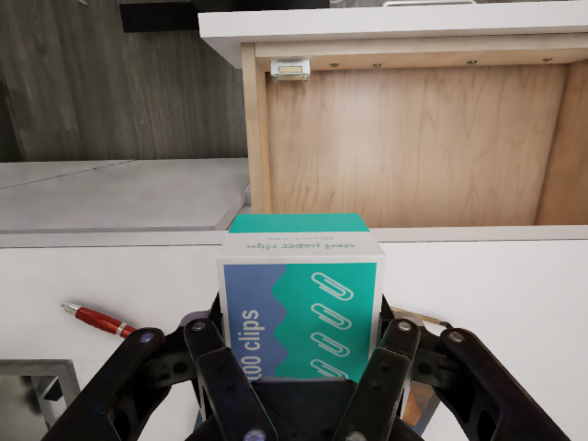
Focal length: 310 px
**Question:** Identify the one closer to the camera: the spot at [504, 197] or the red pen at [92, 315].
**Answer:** The red pen at [92, 315] is in front.

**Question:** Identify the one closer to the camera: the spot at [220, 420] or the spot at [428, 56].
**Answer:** The spot at [220, 420] is in front.

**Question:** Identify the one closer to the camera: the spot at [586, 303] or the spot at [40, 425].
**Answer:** The spot at [586, 303] is in front.

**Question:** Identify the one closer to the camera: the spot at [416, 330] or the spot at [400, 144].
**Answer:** The spot at [416, 330] is in front.

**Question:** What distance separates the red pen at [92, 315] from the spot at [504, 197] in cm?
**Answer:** About 49.0 centimeters apart.

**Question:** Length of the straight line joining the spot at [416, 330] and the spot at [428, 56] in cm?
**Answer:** Just about 28.6 centimeters.

